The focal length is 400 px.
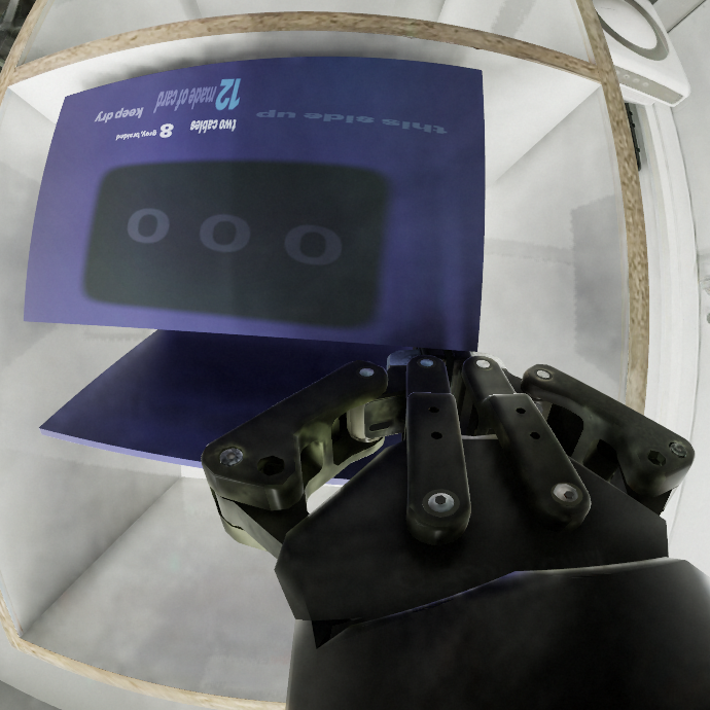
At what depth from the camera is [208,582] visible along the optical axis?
0.224m

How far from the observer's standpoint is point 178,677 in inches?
5.33

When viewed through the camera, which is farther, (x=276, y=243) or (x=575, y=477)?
(x=276, y=243)

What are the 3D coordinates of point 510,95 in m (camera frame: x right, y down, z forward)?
(0.076, -0.126, 0.156)

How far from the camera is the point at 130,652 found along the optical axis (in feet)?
0.471

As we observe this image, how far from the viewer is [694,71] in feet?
2.488

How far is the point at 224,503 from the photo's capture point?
8.3 cm

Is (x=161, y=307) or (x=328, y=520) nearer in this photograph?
(x=328, y=520)

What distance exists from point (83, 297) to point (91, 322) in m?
0.010

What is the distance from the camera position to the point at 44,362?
18.5cm

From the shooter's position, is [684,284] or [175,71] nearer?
[175,71]

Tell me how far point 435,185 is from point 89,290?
127mm

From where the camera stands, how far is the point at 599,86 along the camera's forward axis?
131 millimetres

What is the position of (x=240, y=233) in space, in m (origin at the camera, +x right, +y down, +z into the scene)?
(-0.037, -0.039, 0.121)

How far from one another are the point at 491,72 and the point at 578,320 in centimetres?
12.3

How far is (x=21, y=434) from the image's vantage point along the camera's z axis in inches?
6.33

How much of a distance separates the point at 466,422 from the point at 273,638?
0.550ft

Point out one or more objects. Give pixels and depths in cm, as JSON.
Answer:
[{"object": "dark blue box", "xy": [173, 232], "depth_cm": 12.1}]
